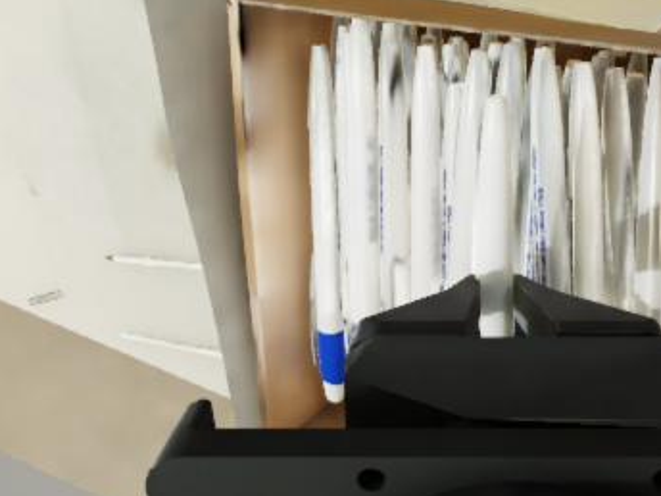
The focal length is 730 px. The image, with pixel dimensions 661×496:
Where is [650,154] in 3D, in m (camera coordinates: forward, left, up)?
(0.186, -0.087, 0.025)

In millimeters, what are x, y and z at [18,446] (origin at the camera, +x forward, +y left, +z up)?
(383, 142, -93)

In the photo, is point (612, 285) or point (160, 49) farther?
point (160, 49)

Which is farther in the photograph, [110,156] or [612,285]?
[110,156]

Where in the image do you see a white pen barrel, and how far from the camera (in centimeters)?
[498,175], 16.7 centimeters

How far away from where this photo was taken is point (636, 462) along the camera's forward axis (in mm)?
92

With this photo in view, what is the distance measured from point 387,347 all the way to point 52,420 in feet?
1.043

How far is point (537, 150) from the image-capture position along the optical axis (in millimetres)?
191

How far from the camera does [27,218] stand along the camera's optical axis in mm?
438

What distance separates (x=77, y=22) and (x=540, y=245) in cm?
24.5

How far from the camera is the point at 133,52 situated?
337 millimetres

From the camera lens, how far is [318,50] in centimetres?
23.9

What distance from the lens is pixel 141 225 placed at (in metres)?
0.385

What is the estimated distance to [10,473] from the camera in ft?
1.965

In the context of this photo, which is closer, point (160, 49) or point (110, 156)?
point (160, 49)

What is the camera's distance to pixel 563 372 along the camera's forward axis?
112 mm

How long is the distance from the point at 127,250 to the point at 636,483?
338 mm

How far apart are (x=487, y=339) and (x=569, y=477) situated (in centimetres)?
2.9
